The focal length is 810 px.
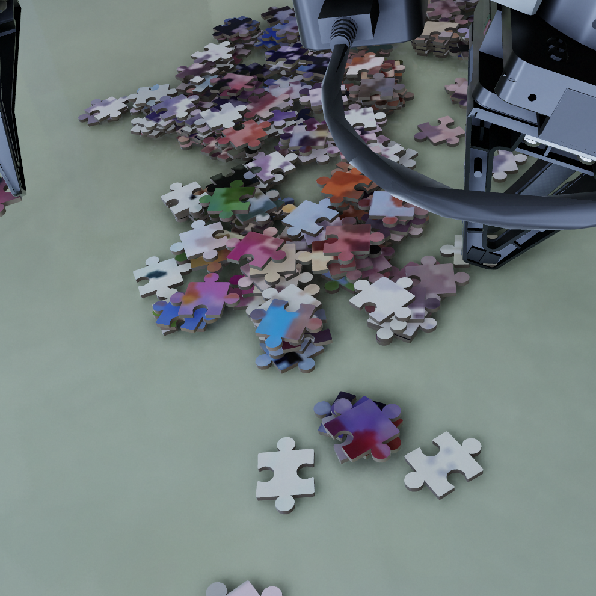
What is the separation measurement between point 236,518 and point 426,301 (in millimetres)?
108

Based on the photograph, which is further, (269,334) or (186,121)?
(186,121)

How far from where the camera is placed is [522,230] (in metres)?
0.304

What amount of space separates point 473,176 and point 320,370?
0.293 ft

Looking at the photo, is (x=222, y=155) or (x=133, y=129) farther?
(x=133, y=129)

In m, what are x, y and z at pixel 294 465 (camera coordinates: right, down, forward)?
(-0.001, 0.054, 0.263)

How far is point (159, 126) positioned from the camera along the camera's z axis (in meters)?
0.424

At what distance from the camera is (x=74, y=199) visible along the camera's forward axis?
400mm

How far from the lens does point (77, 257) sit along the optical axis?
36.5 cm

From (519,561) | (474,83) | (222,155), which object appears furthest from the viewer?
(222,155)

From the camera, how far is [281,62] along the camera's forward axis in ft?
1.490

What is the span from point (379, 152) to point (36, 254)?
0.164 meters

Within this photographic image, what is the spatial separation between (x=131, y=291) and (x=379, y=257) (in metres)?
0.105

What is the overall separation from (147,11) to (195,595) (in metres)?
0.436

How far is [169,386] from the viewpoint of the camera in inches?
11.81

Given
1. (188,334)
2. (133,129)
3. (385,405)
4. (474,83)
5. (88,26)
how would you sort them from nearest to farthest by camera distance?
(474,83), (385,405), (188,334), (133,129), (88,26)

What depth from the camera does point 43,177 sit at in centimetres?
42.0

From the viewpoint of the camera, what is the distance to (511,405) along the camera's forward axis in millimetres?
272

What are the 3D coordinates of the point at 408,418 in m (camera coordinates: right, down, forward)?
(0.037, 0.041, 0.274)

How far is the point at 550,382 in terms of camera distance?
0.910 feet

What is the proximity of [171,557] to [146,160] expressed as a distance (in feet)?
0.752

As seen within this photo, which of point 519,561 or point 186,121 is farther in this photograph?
point 186,121

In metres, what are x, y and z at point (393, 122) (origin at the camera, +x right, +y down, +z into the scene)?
(0.048, -0.089, 0.412)
